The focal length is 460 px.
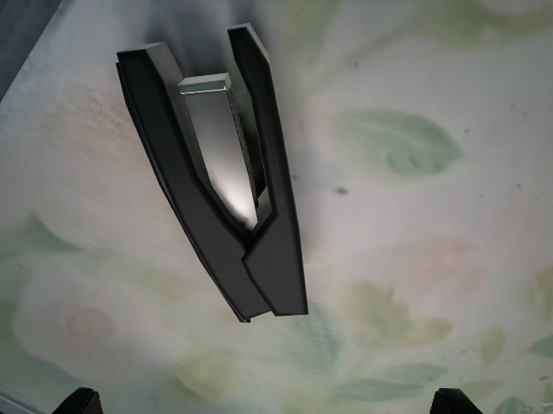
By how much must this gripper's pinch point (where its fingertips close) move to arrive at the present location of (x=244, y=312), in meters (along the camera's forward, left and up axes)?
(0.070, 0.012, 0.004)

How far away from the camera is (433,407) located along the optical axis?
100 millimetres

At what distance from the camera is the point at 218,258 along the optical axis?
0.529 ft

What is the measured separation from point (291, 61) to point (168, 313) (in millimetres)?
124

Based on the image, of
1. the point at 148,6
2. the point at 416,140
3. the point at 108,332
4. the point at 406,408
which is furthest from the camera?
the point at 406,408

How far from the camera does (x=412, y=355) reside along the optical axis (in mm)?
225

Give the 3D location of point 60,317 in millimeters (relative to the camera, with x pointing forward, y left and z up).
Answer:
(211, 99, -51)

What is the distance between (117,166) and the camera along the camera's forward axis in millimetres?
183

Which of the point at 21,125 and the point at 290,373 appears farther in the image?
the point at 290,373

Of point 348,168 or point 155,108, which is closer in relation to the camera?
point 155,108

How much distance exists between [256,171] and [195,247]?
1.69 inches

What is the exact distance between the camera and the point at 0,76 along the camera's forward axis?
18.2 centimetres

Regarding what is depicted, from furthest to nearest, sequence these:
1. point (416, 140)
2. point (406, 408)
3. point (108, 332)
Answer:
point (406, 408)
point (108, 332)
point (416, 140)

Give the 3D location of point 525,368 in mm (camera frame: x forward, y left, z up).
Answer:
(230, -125, -81)

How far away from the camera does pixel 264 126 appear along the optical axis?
0.465 ft

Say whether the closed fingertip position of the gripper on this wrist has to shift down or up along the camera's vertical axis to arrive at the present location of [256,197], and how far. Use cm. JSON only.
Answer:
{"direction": "up", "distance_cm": 4.6}

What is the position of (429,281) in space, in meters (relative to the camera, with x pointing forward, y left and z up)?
(0.208, -0.069, -0.034)

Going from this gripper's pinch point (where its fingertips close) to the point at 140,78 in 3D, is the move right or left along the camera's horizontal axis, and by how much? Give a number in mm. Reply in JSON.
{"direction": "left", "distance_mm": 41}

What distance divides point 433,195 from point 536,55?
0.208 feet

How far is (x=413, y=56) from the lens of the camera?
16.9 centimetres

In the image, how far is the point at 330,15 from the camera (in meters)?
0.163

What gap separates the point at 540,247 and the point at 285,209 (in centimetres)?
12.5

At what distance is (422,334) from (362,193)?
0.081 m

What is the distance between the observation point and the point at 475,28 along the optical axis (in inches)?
6.52

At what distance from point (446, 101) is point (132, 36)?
0.389 feet

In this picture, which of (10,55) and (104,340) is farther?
(104,340)

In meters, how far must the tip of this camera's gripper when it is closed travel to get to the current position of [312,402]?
0.148
